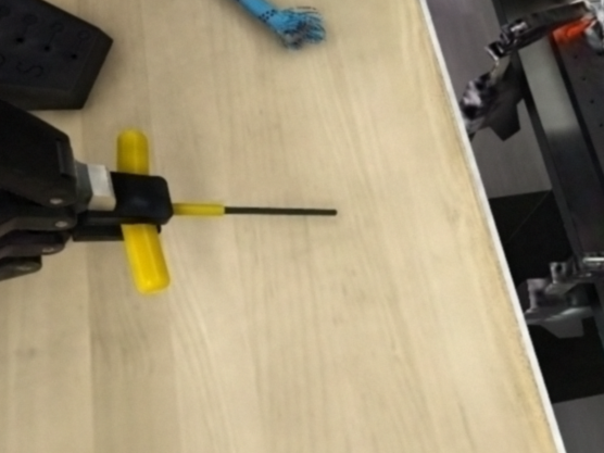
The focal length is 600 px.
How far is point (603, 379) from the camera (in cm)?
106.9
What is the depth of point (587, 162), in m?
0.544
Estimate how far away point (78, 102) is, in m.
0.374
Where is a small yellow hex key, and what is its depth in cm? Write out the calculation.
Location: (151, 272)
Opposite edges: (137, 223), (155, 292)
Apparent size = √((155 - 137)² + (292 - 223)²) = 71 px
True size ≈ 3.1 cm
Depth = focal length × true size / apparent size = 600 × 3.1 / 71 = 26.2 cm
